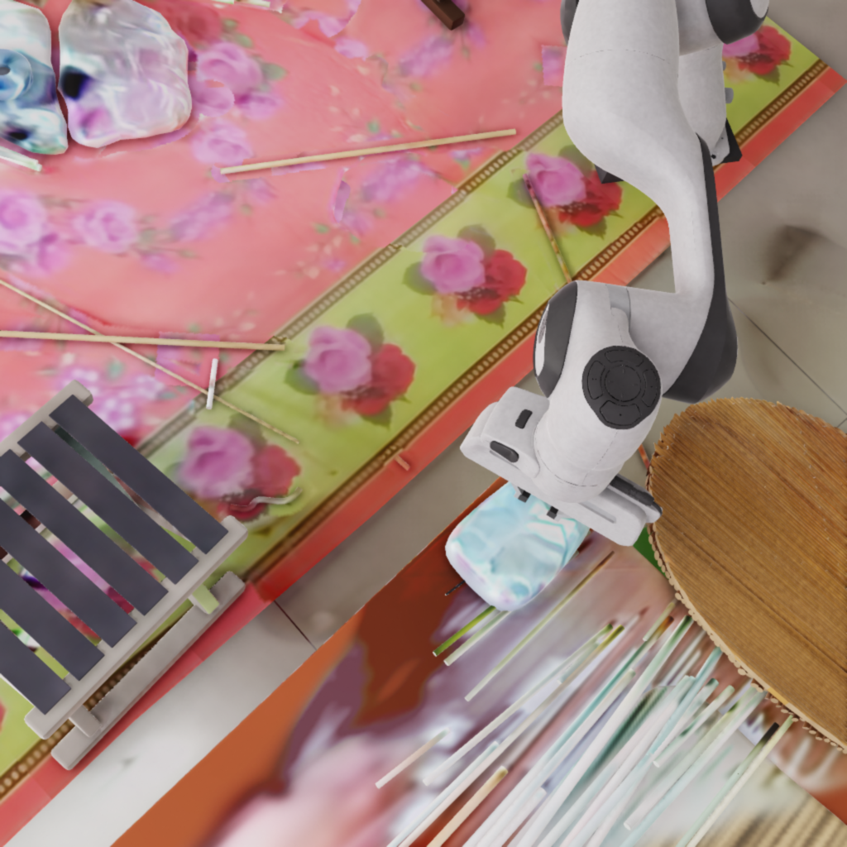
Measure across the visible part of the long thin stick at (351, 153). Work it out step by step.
True span ≈ 46.0 cm
Endpoints: (220, 171), (516, 131)
Apparent span = √((516 − 220)² + (171 − 131)²) = 299 px
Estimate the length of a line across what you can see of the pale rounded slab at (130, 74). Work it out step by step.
True span ≈ 18.4 cm
Endpoints: (59, 74), (187, 74)
Apparent span = 187 − 59 = 128 px
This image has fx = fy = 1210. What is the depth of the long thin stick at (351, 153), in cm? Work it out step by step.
Distance from the camera = focal length × true span / apparent span = 1210 × 46.0 / 299 = 186.2 cm
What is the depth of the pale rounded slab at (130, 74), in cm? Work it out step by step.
Distance from the camera = focal length × true span / apparent span = 1210 × 18.4 / 128 = 173.9 cm
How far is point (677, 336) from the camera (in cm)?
108.5
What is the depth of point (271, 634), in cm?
150.5
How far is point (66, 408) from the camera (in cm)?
134.0
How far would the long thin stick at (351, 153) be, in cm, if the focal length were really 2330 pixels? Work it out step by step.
Distance from the camera = focal length × true span / apparent span = 2330 × 46.0 / 299 = 358.5 cm
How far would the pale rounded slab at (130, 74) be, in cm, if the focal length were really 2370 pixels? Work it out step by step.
Distance from the camera = focal length × true span / apparent span = 2370 × 18.4 / 128 = 340.7 cm
